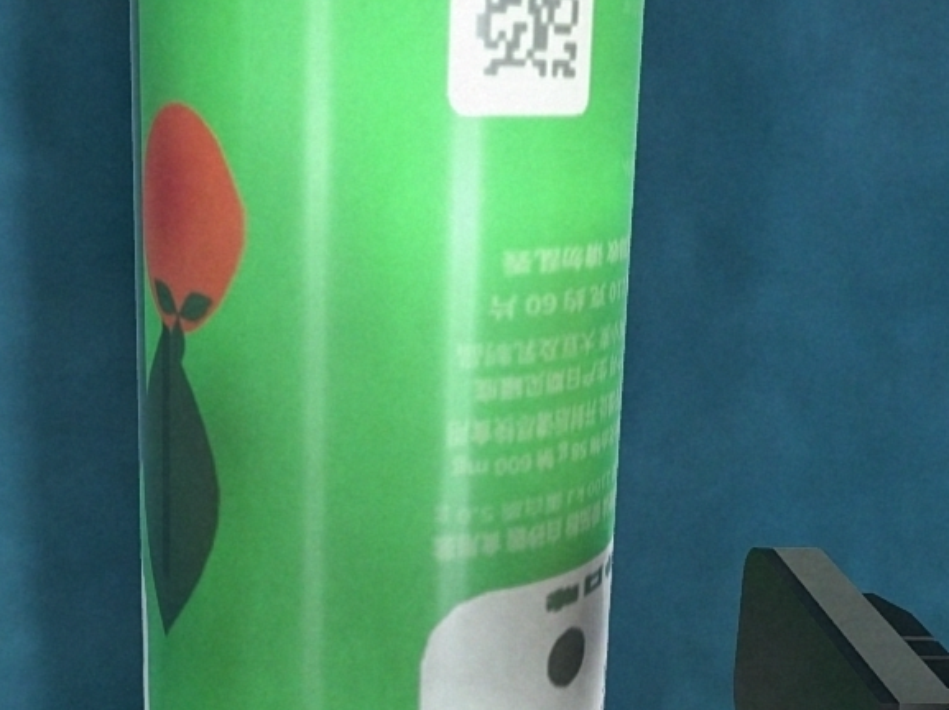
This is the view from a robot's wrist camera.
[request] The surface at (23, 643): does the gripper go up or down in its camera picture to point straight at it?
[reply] Down.
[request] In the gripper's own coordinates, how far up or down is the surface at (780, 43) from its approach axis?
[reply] Up by 6.2 centimetres.
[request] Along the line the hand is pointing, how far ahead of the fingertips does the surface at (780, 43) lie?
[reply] 8.9 centimetres.
